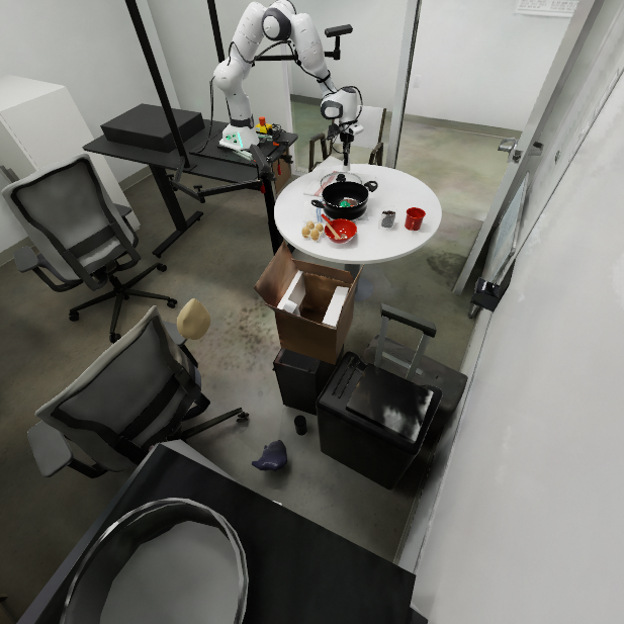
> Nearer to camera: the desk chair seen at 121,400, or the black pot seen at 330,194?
Measured from the camera, the closer of the desk chair seen at 121,400 and the black pot seen at 330,194 is the desk chair.
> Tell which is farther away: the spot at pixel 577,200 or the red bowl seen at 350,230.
Between the red bowl seen at 350,230 and the spot at pixel 577,200, the one that lies farther from the camera is the red bowl seen at 350,230.
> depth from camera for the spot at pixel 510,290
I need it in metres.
In camera coordinates, the spot at pixel 510,290 has a depth of 1.31 m.
